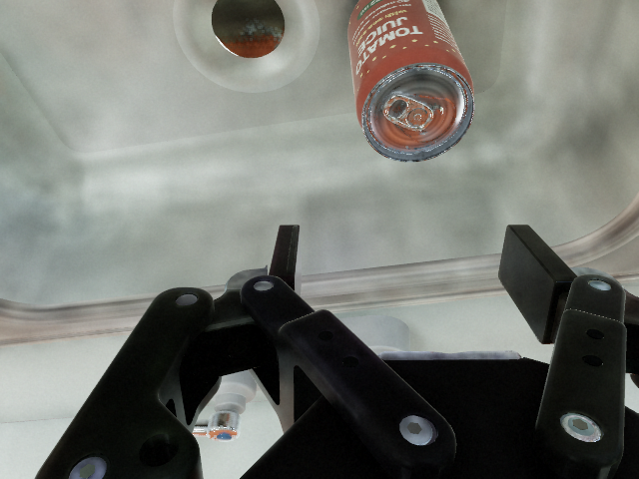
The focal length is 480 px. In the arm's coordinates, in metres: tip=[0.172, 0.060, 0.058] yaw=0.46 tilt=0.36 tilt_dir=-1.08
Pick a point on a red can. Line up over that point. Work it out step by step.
Red can: at (423, 71)
Going straight down, the gripper lands at: (376, 112)
Offset right in the image ~ 0.020 m
Offset up in the image ~ 0.020 m
Image right, in the arm's axes = (cos(yaw), sin(yaw)) = (cos(0.46), sin(0.46)) = (0.896, 0.444)
Image up, in the arm's axes = (-sin(yaw), cos(yaw)) = (-0.444, 0.896)
Move = offset right * image right + offset up * image up = 0.020 * (0.896, 0.444) + 0.020 * (-0.444, 0.896) = (0.009, 0.027) m
Goal = tip + move = (0.172, 0.060) + (0.009, 0.027) = (0.181, 0.087) m
Distance to move = sqrt(0.009**2 + 0.027**2) = 0.028 m
Lined up to begin with (within 0.02 m)? 0.028 >= 0.02, so no
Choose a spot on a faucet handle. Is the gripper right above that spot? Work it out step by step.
Faucet handle: at (227, 428)
Going straight down, the gripper lands at: (376, 112)
Offset right in the image ~ -0.088 m
Offset up in the image ~ -0.178 m
Image right, in the arm's axes = (cos(yaw), sin(yaw)) = (cos(0.46), sin(0.46)) = (0.896, 0.444)
Image up, in the arm's axes = (-sin(yaw), cos(yaw)) = (-0.444, 0.896)
Move = offset right * image right + offset up * image up = -0.088 * (0.896, 0.444) + (-0.178) * (-0.444, 0.896) = (0.000, -0.199) m
Goal = tip + move = (0.172, 0.060) + (0.000, -0.199) = (0.172, -0.139) m
Distance to move = sqrt(0.000**2 + (-0.199)**2) = 0.199 m
Lined up (within 0.02 m)? 0.199 >= 0.02, so no
